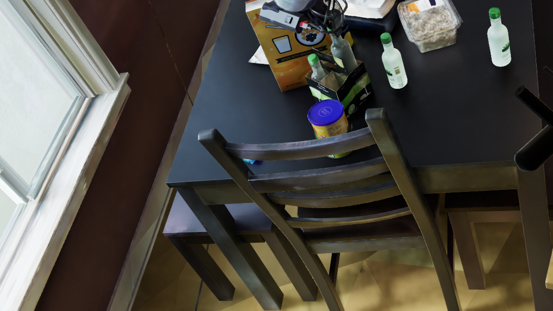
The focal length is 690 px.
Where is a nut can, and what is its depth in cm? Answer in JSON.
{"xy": [336, 122], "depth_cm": 162.8}
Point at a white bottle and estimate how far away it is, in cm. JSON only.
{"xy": [498, 34], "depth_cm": 167.6}
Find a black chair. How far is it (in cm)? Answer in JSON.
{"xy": [319, 232], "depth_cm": 193.7}
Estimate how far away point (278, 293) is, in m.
2.332
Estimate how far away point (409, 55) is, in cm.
188.3
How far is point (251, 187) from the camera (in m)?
1.644
